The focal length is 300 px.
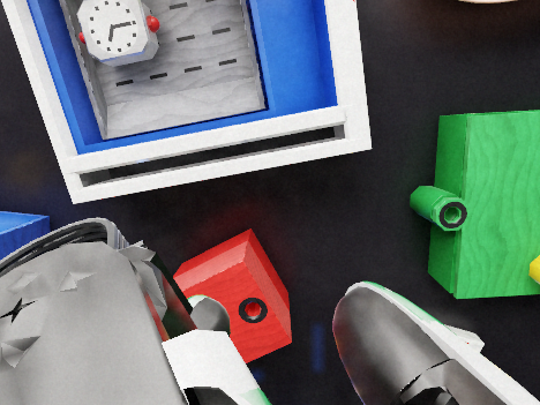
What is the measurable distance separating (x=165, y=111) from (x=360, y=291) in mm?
141

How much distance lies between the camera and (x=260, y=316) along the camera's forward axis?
0.166m

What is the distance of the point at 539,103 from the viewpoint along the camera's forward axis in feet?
0.618

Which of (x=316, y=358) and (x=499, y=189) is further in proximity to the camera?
(x=316, y=358)

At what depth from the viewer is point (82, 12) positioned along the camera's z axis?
148mm

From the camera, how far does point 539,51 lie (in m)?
0.182

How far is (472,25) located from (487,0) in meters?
0.028

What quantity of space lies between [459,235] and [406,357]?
13.1 cm

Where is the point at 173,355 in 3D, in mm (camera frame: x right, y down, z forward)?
(-5, 8, 17)

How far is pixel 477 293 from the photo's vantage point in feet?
0.598

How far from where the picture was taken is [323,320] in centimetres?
22.7

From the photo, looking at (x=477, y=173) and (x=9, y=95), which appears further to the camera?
(x=9, y=95)

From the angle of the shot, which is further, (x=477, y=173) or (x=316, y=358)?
(x=316, y=358)

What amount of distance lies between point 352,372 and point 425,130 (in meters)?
0.163

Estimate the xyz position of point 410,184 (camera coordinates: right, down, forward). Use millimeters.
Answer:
(94, -12, 202)

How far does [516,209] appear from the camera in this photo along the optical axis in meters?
0.170

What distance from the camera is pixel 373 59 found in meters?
0.185

